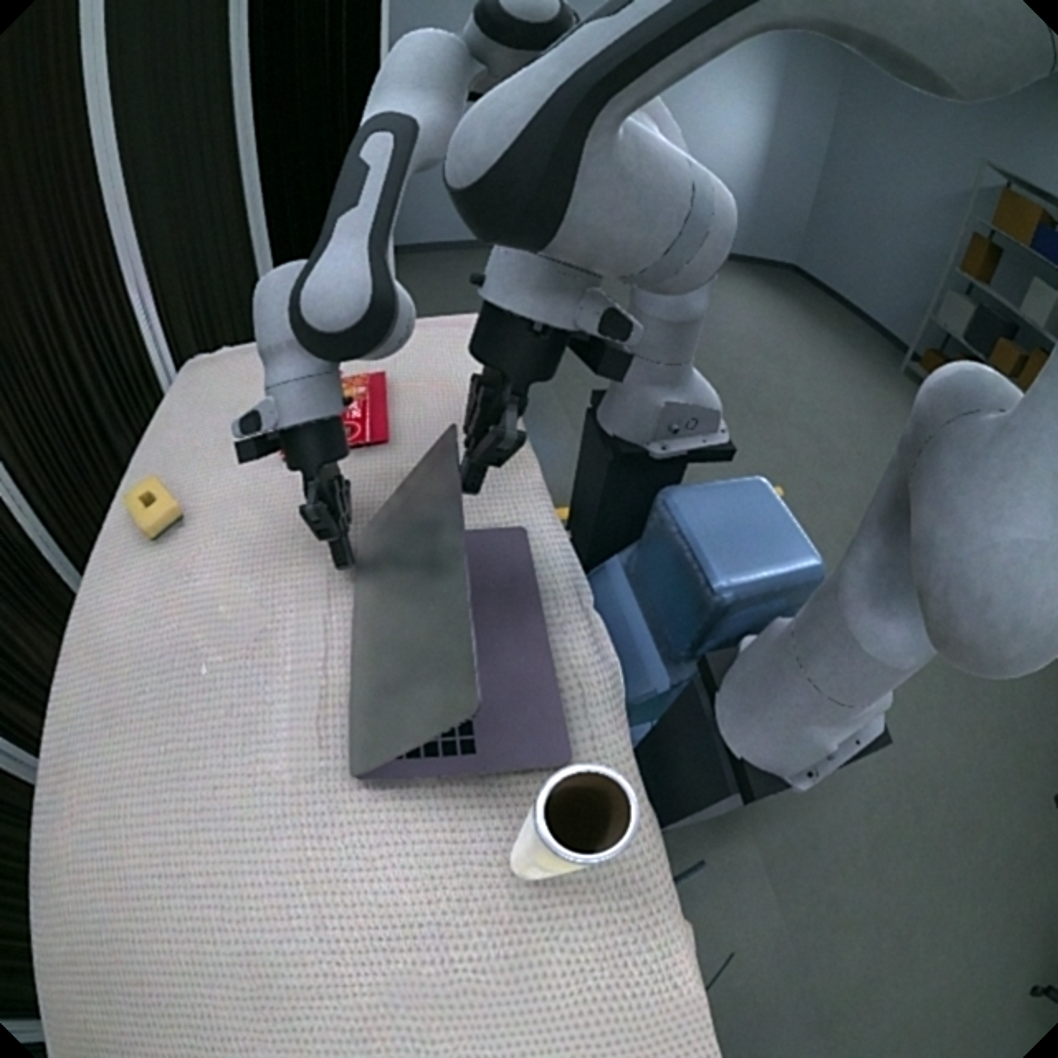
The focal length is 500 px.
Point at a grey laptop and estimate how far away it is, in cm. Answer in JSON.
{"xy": [422, 676], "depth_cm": 36.0}
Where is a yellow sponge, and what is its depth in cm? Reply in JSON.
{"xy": [162, 513], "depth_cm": 57.4}
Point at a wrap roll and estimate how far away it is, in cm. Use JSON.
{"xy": [587, 824], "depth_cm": 21.8}
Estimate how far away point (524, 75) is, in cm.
16.2
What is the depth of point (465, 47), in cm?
36.9
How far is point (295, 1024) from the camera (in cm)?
24.4
